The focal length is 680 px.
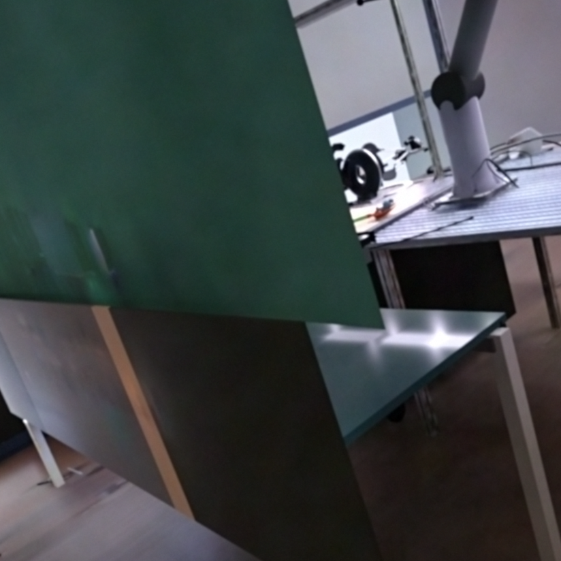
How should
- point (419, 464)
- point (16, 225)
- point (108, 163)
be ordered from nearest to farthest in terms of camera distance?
1. point (108, 163)
2. point (16, 225)
3. point (419, 464)

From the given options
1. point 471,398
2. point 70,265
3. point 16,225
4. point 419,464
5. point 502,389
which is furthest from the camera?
point 471,398

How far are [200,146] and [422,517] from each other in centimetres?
158.4

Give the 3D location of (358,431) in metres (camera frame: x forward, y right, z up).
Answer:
(1.274, 0.145, -0.281)

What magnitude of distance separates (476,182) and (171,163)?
5.110 feet

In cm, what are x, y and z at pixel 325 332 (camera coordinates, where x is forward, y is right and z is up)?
(183.8, 11.8, -14.0)

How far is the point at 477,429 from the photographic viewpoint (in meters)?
2.58

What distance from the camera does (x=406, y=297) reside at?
2.78m

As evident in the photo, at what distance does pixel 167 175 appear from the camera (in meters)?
1.16

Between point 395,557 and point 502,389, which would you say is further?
point 395,557

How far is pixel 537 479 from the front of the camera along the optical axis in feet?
5.33

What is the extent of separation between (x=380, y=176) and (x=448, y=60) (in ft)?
2.31

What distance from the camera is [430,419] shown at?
261.0 cm

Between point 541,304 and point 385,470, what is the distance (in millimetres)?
1507

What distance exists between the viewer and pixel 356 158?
3.48 meters

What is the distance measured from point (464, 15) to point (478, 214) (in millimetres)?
620

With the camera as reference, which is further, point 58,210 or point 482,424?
point 482,424

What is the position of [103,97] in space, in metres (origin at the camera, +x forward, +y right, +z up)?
(1.223, -0.316, 0.326)

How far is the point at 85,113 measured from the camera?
51.04 inches

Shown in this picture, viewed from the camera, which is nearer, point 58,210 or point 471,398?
point 58,210

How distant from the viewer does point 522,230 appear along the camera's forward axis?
197.9cm

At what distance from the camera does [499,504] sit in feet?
6.96

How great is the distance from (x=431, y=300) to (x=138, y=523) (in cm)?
149.8
